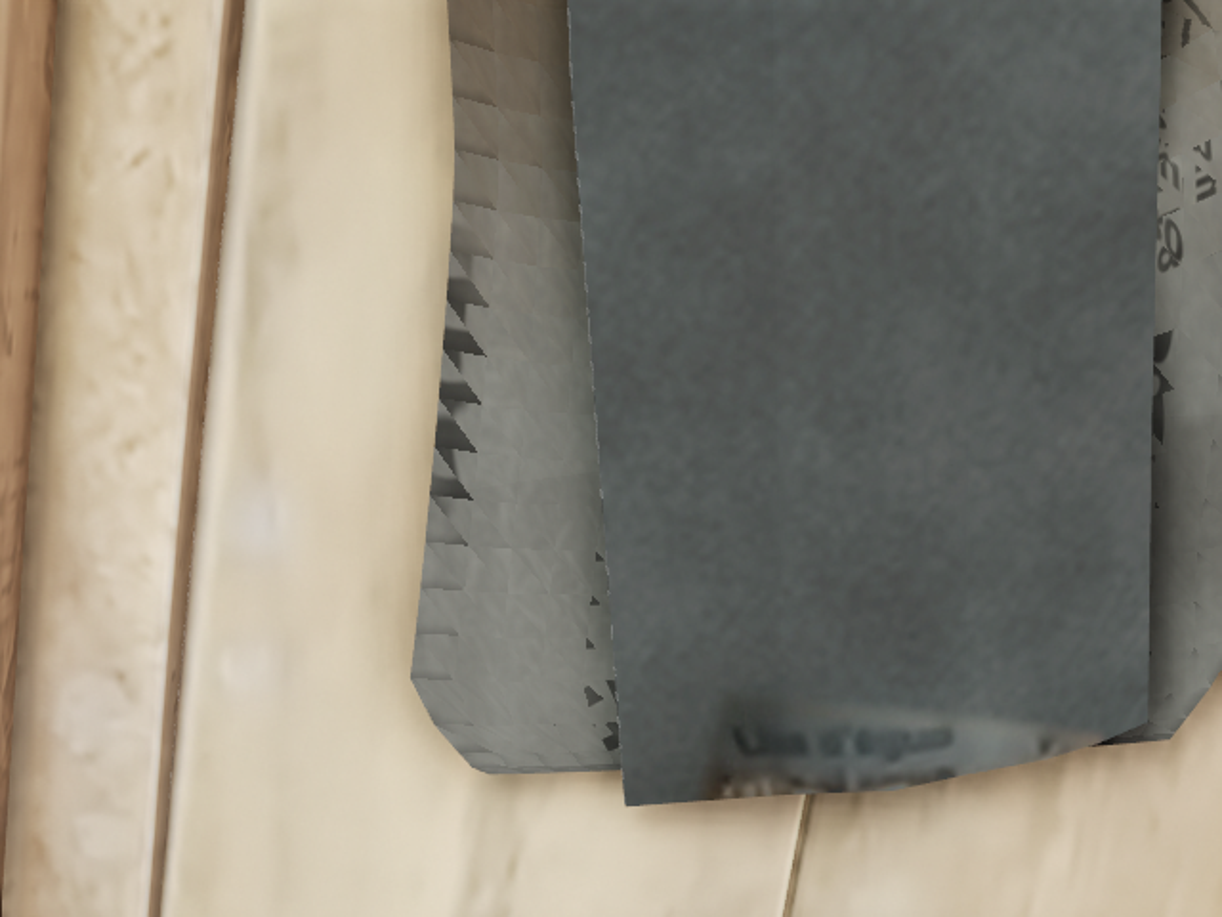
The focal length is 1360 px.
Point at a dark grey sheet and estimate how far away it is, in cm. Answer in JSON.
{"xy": [841, 310], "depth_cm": 18.9}
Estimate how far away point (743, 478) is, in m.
0.20
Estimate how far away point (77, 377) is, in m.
0.20
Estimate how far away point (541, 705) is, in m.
0.21
